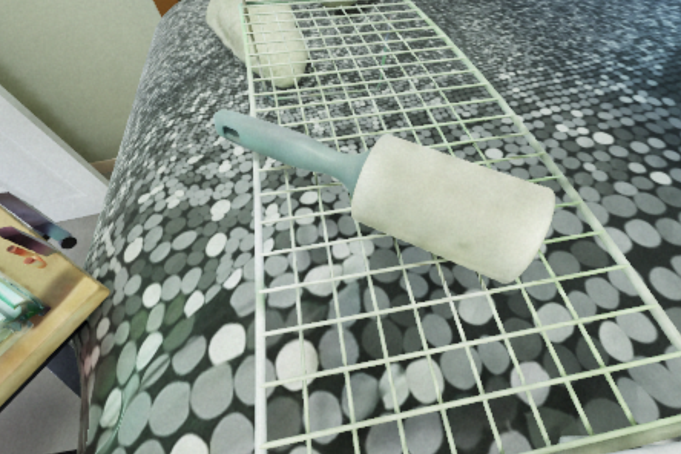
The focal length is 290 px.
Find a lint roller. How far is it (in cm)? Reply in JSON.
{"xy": [511, 227], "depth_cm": 14.6}
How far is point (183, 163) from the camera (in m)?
0.492
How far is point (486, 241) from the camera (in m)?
0.151
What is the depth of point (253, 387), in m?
0.285
